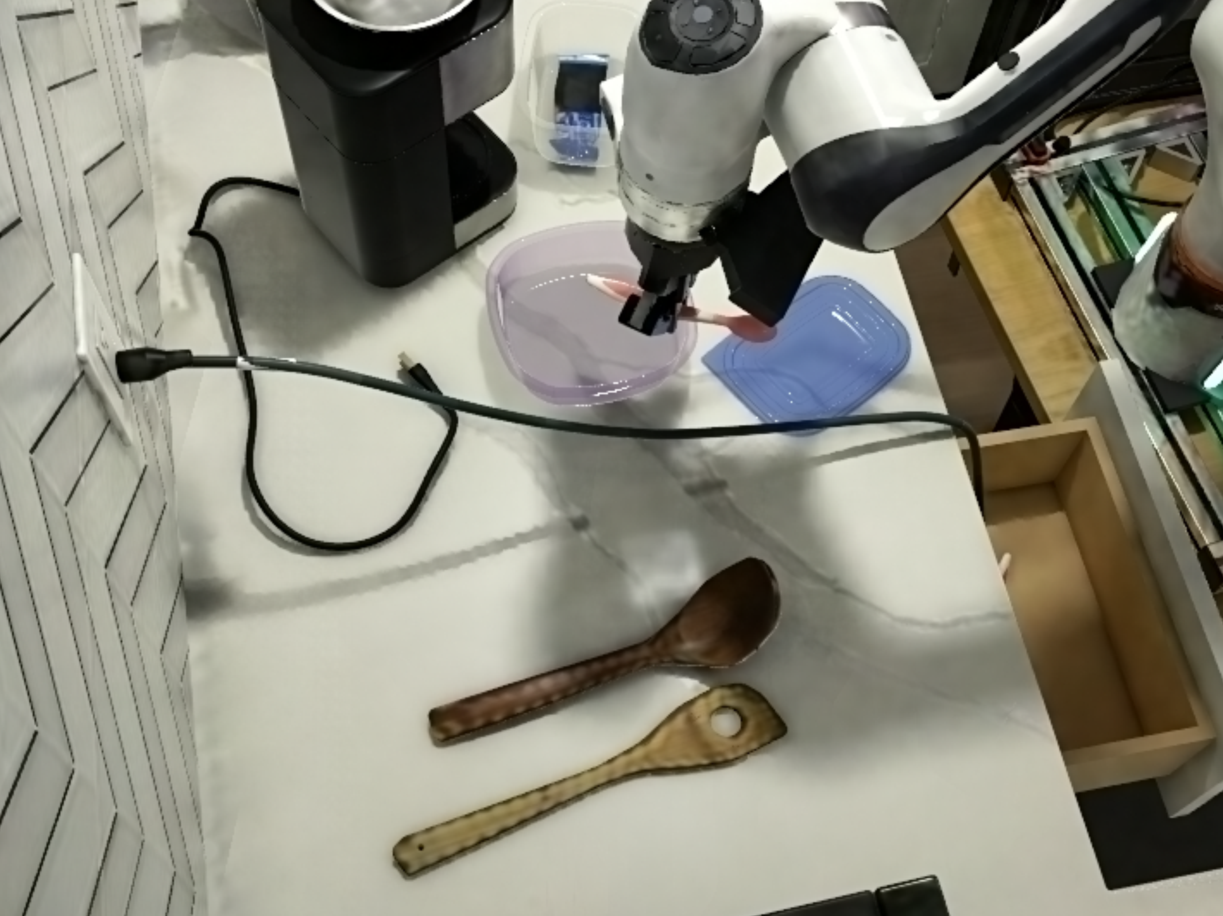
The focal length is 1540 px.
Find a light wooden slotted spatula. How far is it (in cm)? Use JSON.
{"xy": [760, 725], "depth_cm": 115.4}
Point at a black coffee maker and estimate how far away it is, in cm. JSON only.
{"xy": [398, 204], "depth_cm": 122.0}
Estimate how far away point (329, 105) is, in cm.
112.3
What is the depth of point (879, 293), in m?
1.34
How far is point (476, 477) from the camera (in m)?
1.24
